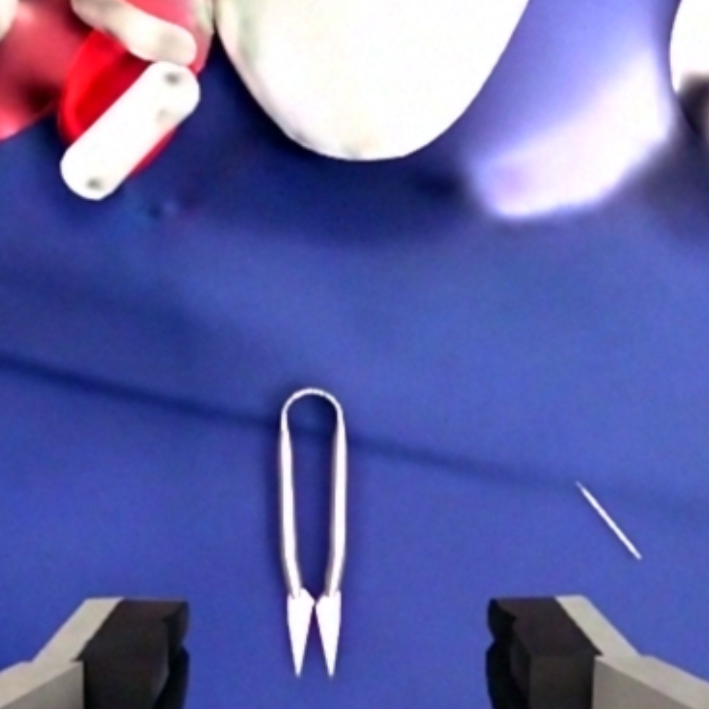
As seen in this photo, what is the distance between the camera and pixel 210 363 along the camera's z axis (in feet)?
0.547

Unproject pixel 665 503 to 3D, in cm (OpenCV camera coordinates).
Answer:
(10.8, 5.2, 17.9)

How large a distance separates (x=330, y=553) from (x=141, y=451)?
0.070 meters

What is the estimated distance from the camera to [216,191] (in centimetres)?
16.4

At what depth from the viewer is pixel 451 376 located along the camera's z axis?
0.565 ft

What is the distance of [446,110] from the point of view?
0.131 m

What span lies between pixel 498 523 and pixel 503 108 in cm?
14.0

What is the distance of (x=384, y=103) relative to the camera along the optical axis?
130mm

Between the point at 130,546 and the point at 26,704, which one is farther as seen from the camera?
the point at 130,546

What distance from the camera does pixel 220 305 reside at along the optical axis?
0.166m

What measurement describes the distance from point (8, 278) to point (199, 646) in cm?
13.6

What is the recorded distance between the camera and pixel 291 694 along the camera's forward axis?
0.573ft

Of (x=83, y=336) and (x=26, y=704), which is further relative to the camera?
(x=83, y=336)

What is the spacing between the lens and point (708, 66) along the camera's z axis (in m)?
0.158

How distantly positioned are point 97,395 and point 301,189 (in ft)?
0.310

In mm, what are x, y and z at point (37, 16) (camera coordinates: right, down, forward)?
(-94, -100, 149)

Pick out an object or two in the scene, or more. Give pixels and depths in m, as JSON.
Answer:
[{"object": "silver thread snips", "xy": [328, 607], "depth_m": 0.168}]
